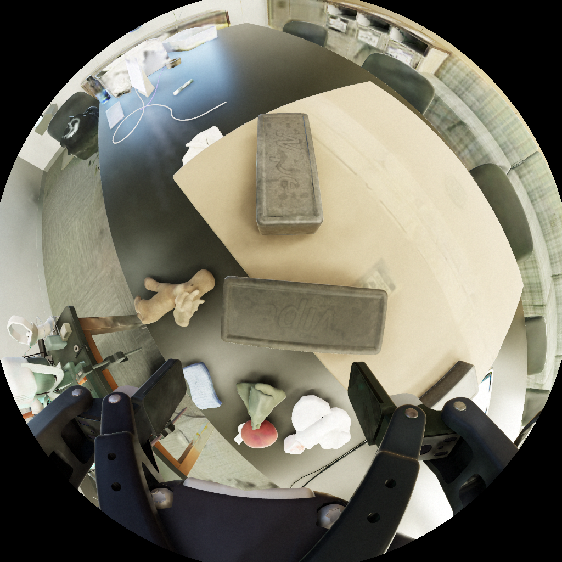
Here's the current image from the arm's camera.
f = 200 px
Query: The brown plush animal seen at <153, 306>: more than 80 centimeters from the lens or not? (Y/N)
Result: N
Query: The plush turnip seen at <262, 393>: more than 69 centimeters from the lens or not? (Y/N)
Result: N
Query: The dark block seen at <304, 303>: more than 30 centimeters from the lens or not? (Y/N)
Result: N
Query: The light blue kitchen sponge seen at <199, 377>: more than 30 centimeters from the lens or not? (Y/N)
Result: Y
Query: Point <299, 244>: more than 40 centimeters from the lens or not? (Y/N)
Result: N
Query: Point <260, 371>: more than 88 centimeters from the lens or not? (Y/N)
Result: N
